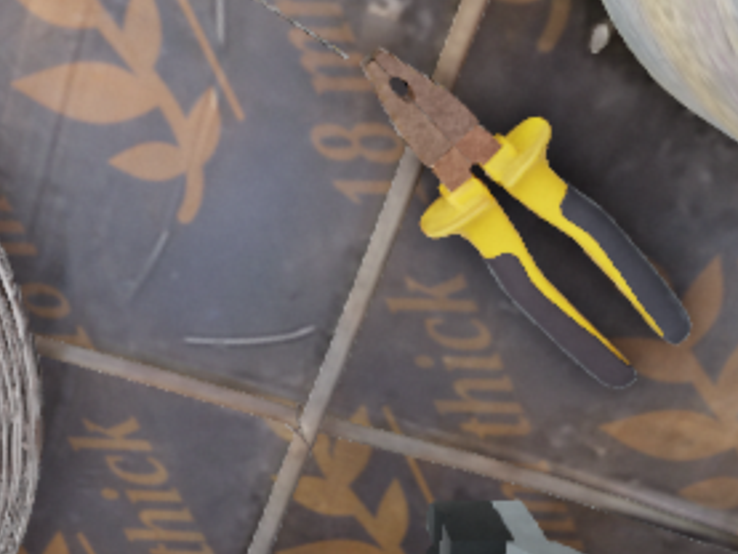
Guess how far the point at (712, 328) is from the lens. [cm] Don't use digits.
Fifty-four centimetres
The point at (376, 398) is how far from the camera? [cm] Don't use digits.
Fifty-four centimetres
How far is the point at (712, 328) away from the point at (376, 398)? [cm] Don't use digits.
Sixteen centimetres
how far is the point at (150, 57) from the point at (337, 230) in real life
[cm] Don't use digits.
Twelve centimetres
the camera and the point at (550, 478) less than 30 centimetres apart? Reply YES or NO.
NO
